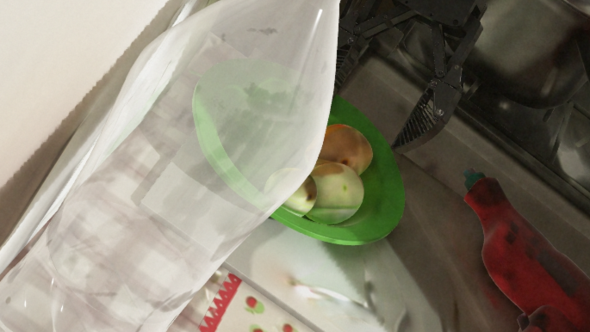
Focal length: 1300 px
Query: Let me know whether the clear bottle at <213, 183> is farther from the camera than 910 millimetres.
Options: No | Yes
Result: No
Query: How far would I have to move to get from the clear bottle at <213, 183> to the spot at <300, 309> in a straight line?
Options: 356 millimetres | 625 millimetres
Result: 356 millimetres
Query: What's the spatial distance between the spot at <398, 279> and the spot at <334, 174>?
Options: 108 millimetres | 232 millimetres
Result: 108 millimetres
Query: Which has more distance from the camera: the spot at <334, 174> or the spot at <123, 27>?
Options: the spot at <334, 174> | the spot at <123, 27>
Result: the spot at <334, 174>
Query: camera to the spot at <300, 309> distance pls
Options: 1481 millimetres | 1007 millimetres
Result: 1007 millimetres
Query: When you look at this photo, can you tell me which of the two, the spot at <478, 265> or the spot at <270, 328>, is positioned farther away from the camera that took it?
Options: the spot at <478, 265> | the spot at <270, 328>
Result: the spot at <478, 265>
